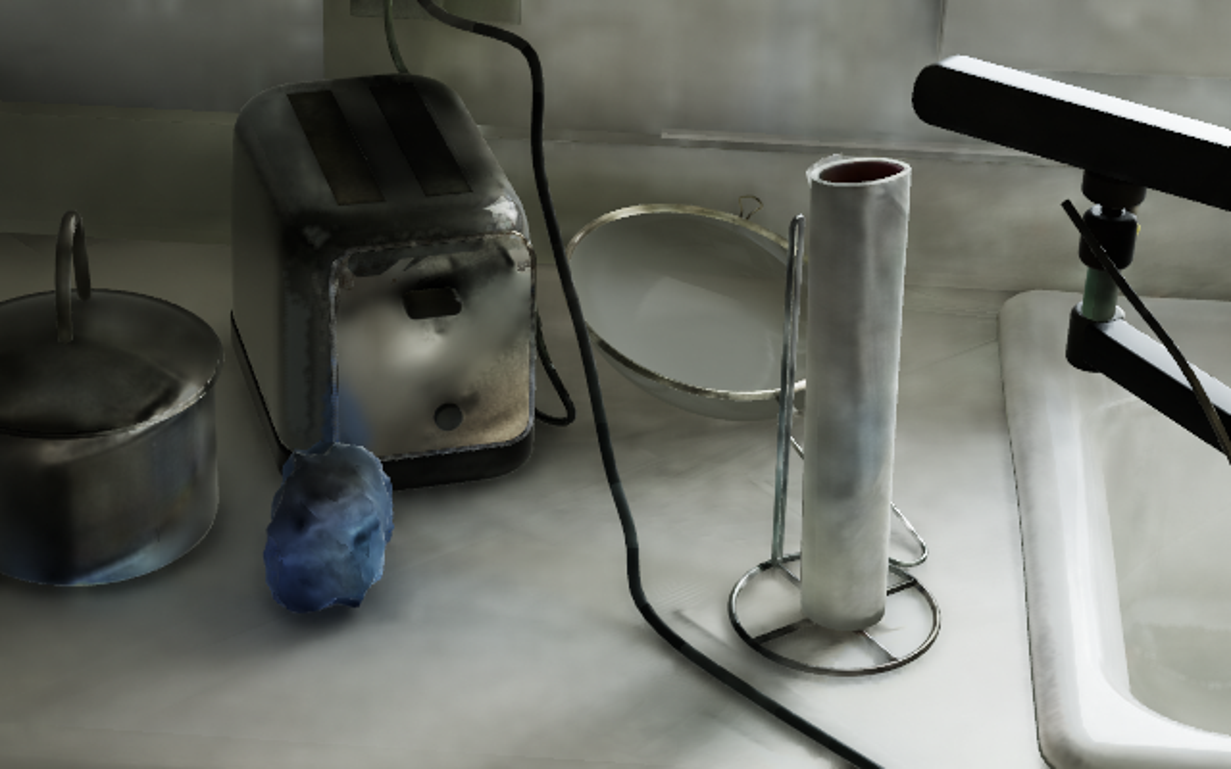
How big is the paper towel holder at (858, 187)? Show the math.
Real size ≈ 28.2 cm
Edge pixels: (835, 630), (859, 157)
Size in the image = √((859 - 835)² + (630 - 157)²) = 474 px
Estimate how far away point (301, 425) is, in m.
1.834
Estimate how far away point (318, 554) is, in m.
1.722
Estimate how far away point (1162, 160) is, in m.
1.339
